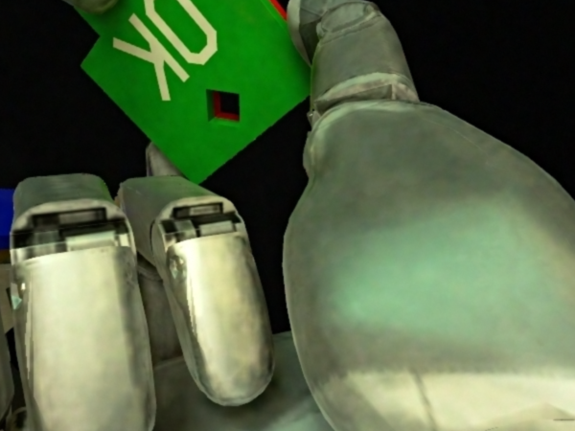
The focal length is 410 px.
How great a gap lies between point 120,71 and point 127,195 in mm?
67

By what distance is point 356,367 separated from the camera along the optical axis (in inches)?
1.73

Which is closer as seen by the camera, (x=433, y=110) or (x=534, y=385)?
(x=534, y=385)

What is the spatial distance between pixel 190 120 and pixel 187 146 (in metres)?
0.010

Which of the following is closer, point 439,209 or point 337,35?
point 439,209

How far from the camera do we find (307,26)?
101mm

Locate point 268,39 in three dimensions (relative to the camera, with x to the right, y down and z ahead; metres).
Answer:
(-0.005, -0.050, 0.115)

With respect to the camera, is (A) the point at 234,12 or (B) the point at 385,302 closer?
(B) the point at 385,302

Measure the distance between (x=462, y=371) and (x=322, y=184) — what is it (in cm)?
3.1

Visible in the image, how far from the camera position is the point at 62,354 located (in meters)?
0.047

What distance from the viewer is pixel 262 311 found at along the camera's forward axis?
0.220 ft

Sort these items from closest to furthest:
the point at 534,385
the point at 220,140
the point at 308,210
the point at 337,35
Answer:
the point at 534,385 → the point at 308,210 → the point at 337,35 → the point at 220,140

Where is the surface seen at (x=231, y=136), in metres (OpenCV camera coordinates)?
(-0.019, -0.026, 0.136)

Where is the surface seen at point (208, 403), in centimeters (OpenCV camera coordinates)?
(-1.4, 3.4, 7.4)

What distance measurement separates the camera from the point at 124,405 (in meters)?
0.048

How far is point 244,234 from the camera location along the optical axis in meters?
0.071

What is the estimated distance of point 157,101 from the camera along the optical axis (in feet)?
0.449

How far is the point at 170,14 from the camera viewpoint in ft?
0.392

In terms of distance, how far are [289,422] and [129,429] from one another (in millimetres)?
33

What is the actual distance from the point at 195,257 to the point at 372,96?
1.74 inches

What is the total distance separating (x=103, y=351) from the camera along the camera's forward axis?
49 mm

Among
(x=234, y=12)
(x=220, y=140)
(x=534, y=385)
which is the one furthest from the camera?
(x=220, y=140)

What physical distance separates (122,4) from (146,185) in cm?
7.0
